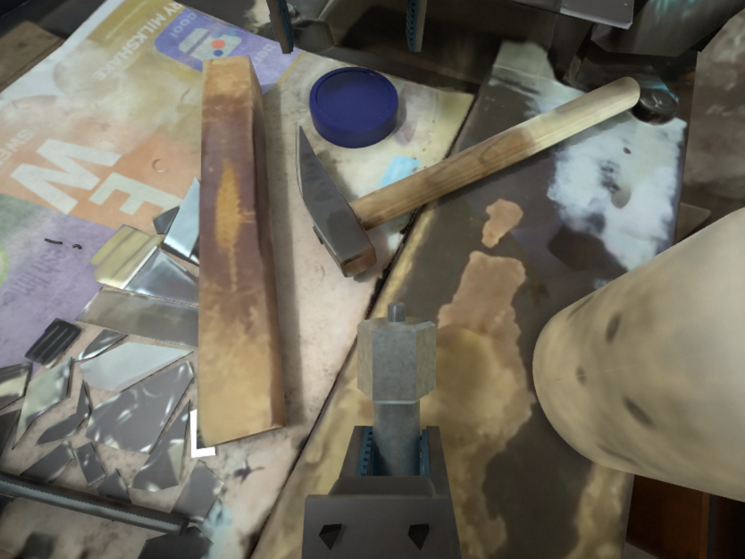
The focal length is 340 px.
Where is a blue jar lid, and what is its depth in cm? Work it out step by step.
Location: (358, 101)
Edge pixels: (309, 107), (399, 107)
Size in the image = 399 - 309 = 90 px
Physical size ~ 7.9 cm
Depth = focal length * physical size / size in the image = 340 * 7.9 / 90 = 29.8 cm
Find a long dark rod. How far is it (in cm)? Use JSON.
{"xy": [90, 505], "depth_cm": 18.8}
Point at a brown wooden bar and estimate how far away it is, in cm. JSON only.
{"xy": [229, 115], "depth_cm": 27.4}
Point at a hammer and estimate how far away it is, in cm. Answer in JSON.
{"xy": [544, 130], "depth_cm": 27.5}
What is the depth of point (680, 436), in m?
0.120
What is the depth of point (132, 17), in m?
0.345
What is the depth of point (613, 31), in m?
0.295
